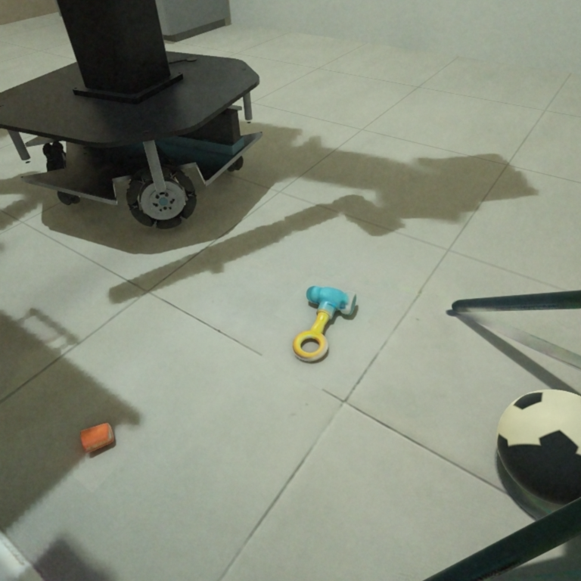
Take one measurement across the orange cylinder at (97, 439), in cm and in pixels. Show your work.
Actual size: about 3.1 cm
Edges: (93, 426), (100, 447)
Size in pixels = sqrt((100 - 93)^2 + (447 - 426)^2) = 22 px
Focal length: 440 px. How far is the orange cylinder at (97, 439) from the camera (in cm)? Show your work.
Depth = focal length * actual size / size in pixels = 440 * 3.1 / 22 = 62.0 cm
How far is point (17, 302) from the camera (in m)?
0.864
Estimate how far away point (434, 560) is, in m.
0.520
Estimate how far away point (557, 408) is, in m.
0.512
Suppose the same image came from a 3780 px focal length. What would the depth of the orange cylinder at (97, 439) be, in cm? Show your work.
Depth = focal length * actual size / size in pixels = 3780 * 3.1 / 22 = 532.6 cm
